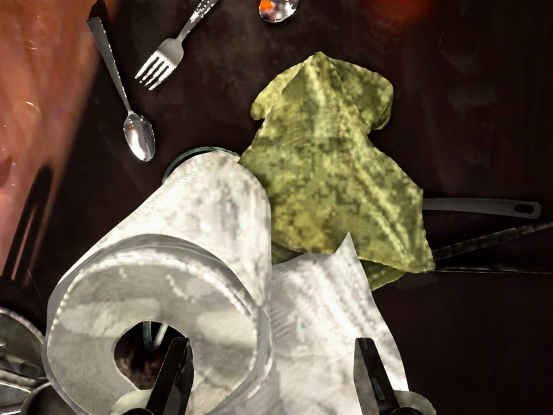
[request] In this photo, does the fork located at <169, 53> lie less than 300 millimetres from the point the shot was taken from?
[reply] no
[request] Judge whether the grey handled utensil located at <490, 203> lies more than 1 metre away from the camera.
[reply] no
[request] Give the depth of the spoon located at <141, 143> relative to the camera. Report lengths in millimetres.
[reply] 461 millimetres
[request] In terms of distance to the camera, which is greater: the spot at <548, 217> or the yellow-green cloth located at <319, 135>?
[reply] the spot at <548, 217>
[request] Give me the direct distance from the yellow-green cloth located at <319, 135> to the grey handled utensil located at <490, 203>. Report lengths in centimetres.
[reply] 25.5 centimetres
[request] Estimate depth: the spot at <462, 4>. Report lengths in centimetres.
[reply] 42.6 centimetres
